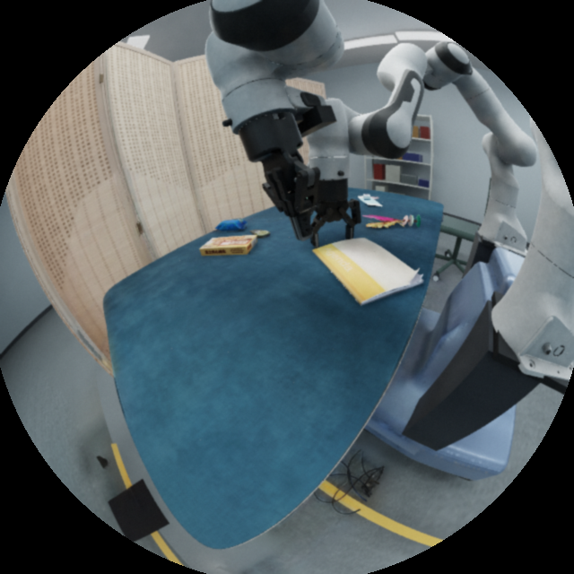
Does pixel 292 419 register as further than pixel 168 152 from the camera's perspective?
No

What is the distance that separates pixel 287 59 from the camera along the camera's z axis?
0.392ft

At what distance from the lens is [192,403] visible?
20.0 cm

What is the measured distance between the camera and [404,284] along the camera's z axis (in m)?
0.315

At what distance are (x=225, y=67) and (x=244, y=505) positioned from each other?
1.495 ft

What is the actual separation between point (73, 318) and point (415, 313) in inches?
26.75

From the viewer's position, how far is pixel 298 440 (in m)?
0.161

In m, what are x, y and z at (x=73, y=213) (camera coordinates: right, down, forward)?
(-0.726, -0.252, 0.392)

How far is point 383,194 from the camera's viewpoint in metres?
0.993

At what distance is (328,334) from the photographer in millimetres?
271

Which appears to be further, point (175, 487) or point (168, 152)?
point (168, 152)

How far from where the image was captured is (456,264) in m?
1.438

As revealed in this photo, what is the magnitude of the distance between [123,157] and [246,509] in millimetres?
881

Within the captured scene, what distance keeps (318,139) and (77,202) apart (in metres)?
0.770

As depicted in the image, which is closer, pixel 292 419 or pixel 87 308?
pixel 292 419

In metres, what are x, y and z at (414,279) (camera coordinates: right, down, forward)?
(0.234, -0.014, 0.326)

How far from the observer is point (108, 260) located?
1.779 ft
